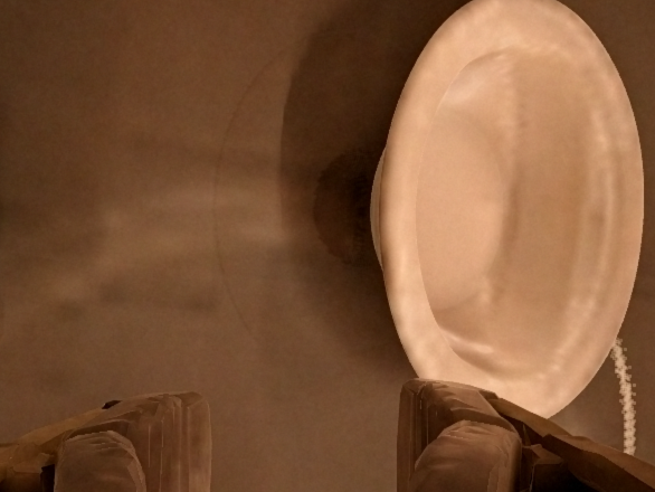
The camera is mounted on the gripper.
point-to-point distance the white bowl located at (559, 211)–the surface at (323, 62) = 12.4 centimetres.
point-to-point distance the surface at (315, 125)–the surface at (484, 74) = 7.1 centimetres.
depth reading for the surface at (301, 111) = 27.0 centimetres.
